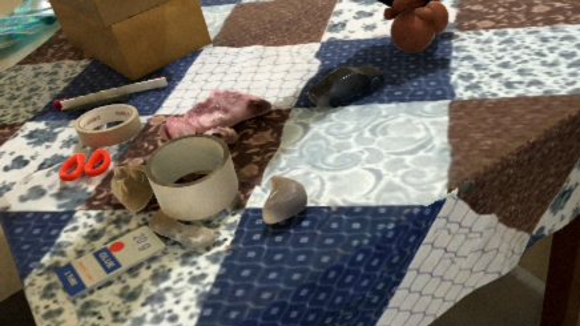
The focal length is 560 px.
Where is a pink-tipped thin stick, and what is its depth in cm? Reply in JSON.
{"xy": [121, 92], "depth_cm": 83.2}
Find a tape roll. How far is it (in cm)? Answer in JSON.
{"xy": [95, 120], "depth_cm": 76.3}
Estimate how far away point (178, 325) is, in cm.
48.7
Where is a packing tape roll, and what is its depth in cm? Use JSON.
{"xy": [188, 152], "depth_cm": 61.4}
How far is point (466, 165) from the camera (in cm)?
59.5
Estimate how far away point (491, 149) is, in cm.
61.0
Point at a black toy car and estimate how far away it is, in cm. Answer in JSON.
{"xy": [342, 80], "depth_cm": 71.2}
